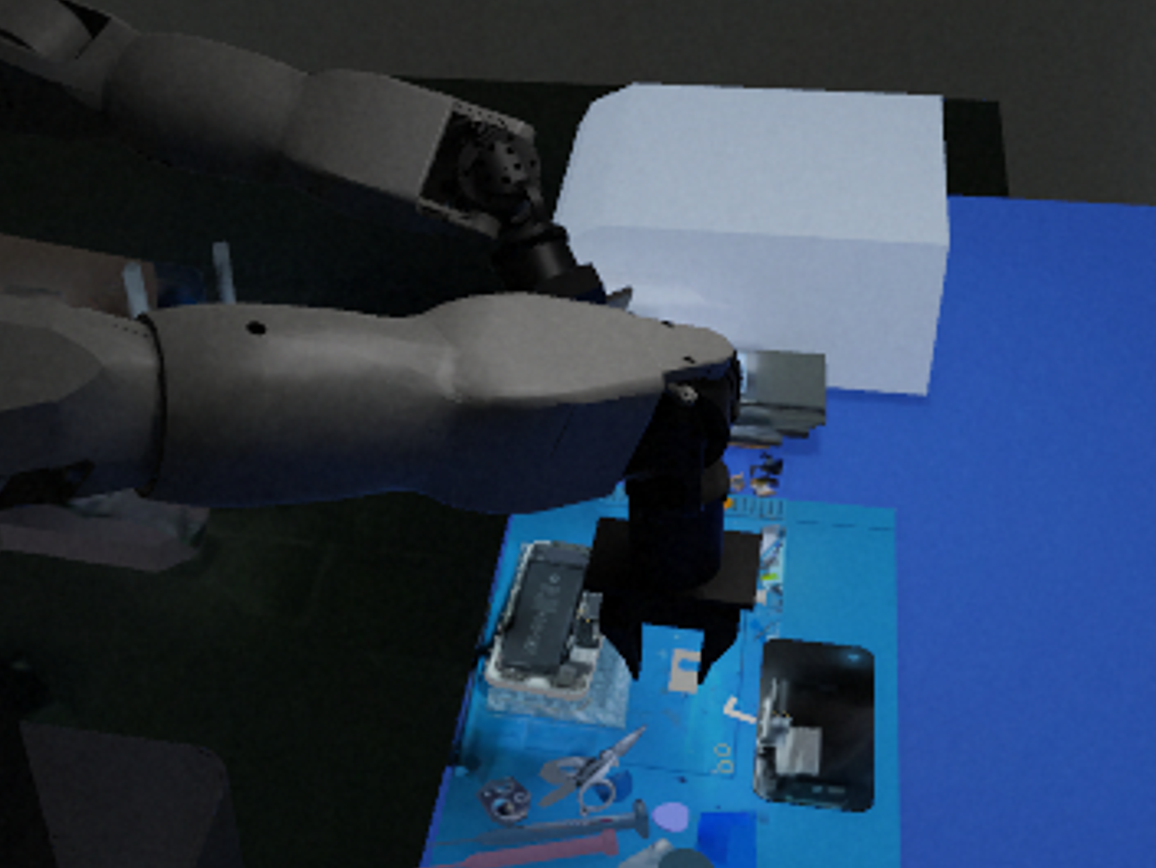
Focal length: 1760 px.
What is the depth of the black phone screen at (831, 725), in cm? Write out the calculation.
Physical span ≈ 7.5 cm
Edges: (757, 725), (874, 725)
Span in the image = 874 - 757 = 117 px
Depth = focal length · physical span / span in the image = 1760 · 7.5 / 117 = 112.8 cm
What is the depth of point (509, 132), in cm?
129.8
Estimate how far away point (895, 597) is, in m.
1.248
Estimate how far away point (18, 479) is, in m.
0.893
